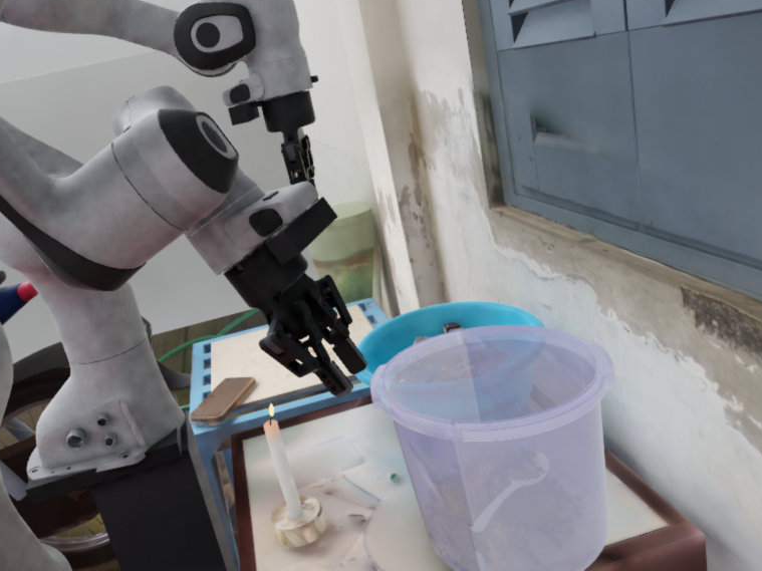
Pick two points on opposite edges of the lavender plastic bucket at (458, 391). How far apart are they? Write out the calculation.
True span ≈ 17.0 cm
Edge pixels: (401, 448), (604, 448)
Apparent span = 604 - 401 = 203 px
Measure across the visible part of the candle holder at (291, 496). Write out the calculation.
True span ≈ 13.9 cm
Edge pixels: (270, 420), (305, 544)
Apparent span = √((305 - 270)² + (544 - 420)²) = 129 px
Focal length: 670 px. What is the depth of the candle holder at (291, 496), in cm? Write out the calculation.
Depth = focal length · true span / apparent span = 670 · 13.9 / 129 = 72.2 cm
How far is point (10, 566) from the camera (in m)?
0.294
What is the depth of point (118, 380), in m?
0.910
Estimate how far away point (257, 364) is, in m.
1.486
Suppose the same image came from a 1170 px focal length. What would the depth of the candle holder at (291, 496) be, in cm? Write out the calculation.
Depth = focal length · true span / apparent span = 1170 · 13.9 / 129 = 126.1 cm
